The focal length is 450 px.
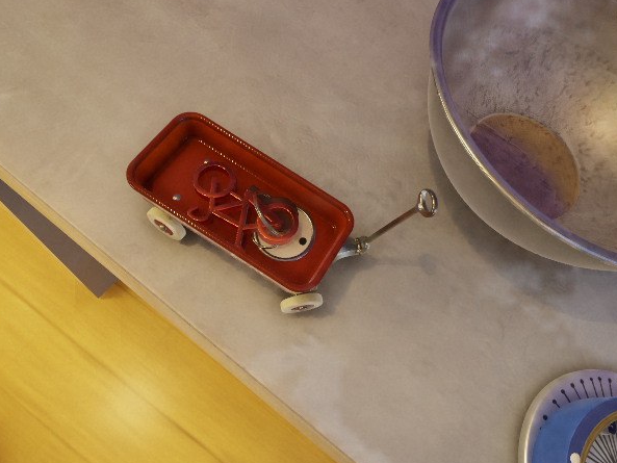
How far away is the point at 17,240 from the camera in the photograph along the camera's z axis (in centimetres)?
97.2

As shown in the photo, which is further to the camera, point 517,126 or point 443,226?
point 517,126

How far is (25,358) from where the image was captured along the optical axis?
892 millimetres

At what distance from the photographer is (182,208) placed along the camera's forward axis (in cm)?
21.7

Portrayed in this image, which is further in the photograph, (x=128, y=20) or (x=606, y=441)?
(x=128, y=20)

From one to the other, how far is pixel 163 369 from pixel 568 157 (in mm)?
845

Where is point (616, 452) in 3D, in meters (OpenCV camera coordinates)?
(0.155, 0.111, 0.228)

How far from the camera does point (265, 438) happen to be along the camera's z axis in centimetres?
90.9

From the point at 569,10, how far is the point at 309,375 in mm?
277

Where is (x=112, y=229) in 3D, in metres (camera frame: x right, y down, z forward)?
(-0.100, -0.001, 0.234)

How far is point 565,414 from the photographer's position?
0.219 m

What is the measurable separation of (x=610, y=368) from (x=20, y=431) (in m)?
0.961

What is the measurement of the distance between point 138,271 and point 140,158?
58 mm

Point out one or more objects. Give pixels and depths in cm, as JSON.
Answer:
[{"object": "red bicycle key fob", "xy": [266, 223], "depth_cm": 20.8}, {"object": "white round disc", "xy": [583, 384], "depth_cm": 23.9}, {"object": "red toy wagon", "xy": [194, 142], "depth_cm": 23.2}, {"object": "blue masking tape", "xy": [568, 459], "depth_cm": 19.8}, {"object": "round key tag", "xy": [291, 252], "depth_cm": 21.7}]

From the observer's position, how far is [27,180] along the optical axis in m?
0.236

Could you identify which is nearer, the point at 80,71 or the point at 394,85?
the point at 80,71

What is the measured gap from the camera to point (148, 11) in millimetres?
291

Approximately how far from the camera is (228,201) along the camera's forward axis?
0.223 m
